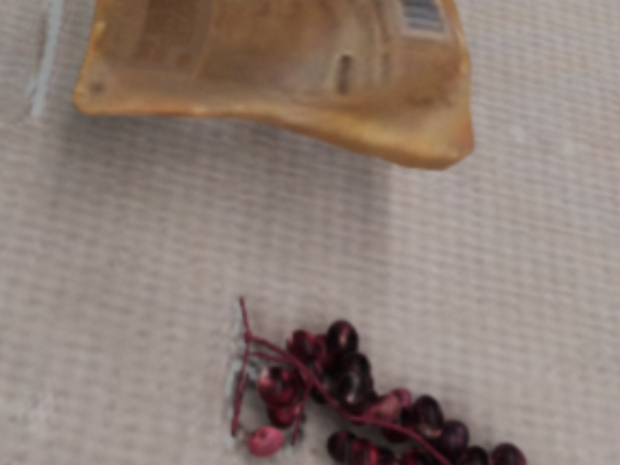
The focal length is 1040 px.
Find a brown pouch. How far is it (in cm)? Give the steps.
Position in the image: (394, 97)
Edges: (94, 20), (471, 82)
Size in pixels = √((471 - 94)² + (82 - 20)²) = 382 px
Actual size ≈ 18.6 cm
Distance = focal length · actual size / size in pixels = 1040 · 18.6 / 382 = 50.6 cm
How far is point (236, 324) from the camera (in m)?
0.540
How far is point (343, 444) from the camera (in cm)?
50.2
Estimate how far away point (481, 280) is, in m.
0.594
